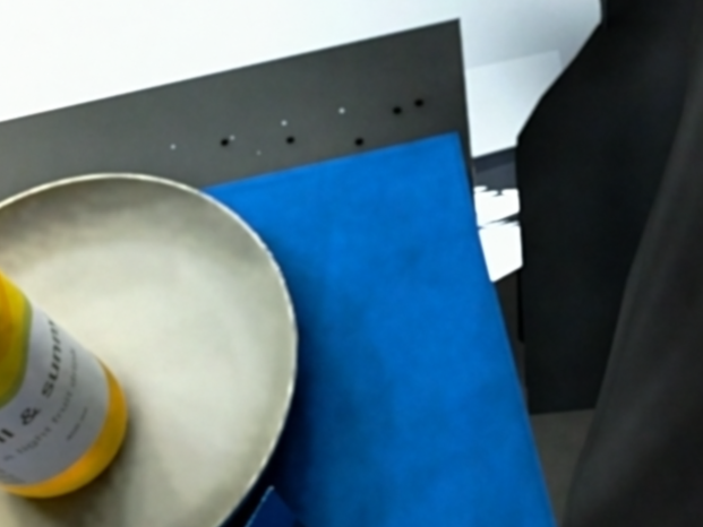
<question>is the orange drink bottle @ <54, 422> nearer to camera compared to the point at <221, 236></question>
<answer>Yes.</answer>
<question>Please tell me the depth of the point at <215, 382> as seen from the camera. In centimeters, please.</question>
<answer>The camera is 41.6 centimeters from the point at <215, 382>.</answer>
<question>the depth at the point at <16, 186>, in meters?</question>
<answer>That's 0.496 meters.</answer>
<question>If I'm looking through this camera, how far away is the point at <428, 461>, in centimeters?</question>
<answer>The depth is 38.3 centimeters.</answer>
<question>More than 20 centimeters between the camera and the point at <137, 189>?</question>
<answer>Yes.</answer>
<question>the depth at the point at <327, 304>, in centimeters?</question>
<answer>Roughly 42.6 centimeters from the viewpoint.</answer>
